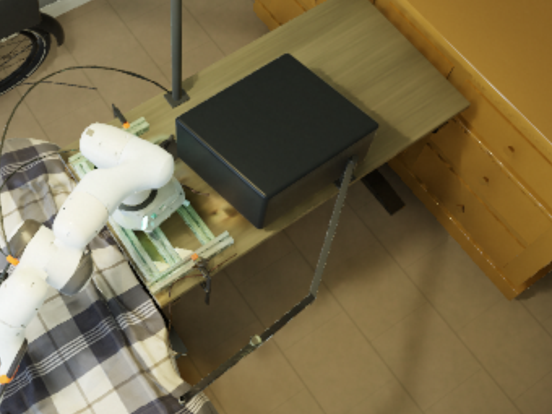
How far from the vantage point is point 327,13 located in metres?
2.502

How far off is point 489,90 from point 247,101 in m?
0.814

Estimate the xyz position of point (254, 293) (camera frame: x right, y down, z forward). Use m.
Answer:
(-0.090, 0.340, 2.825)

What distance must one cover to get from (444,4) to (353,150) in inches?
28.48

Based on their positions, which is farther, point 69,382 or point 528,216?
point 528,216

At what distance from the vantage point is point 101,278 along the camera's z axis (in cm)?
205.0

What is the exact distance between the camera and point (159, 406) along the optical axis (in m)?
1.911

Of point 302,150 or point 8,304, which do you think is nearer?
point 8,304

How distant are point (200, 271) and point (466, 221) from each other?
4.201 feet

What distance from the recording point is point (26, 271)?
1565 mm

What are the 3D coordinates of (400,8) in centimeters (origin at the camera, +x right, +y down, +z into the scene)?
(43.9, -70.6, 254.8)

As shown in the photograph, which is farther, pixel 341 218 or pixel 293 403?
pixel 341 218

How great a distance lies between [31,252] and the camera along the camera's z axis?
1.577 m

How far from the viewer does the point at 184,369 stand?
2.663m

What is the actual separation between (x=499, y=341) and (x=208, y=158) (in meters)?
1.500

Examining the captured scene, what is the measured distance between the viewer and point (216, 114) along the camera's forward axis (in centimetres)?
202.1

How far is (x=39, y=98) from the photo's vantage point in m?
3.087

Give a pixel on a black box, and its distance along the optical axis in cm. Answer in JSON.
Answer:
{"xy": [289, 106], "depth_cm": 205.6}
